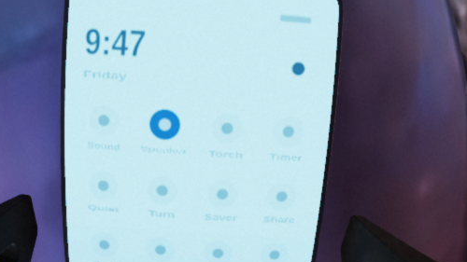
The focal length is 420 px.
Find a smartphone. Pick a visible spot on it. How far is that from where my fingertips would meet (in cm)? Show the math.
Where the fingertips would meet: pixel (189, 227), depth ≈ 11.3 cm
Smartphone: pixel (241, 151), depth ≈ 10.6 cm
Forward = object depth − fingertip depth = 10.6 − 11.3 = -0.7 cm
Right of the fingertips ≈ 1.4 cm
Down from the fingertips ≈ -2.2 cm
Total distance = √(forward² + right² + down²) = √((-0.7)² + 1.4² + (-2.2)²) = 2.7 cm
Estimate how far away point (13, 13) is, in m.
0.108
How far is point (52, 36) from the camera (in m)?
0.109
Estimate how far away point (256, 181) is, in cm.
10.7
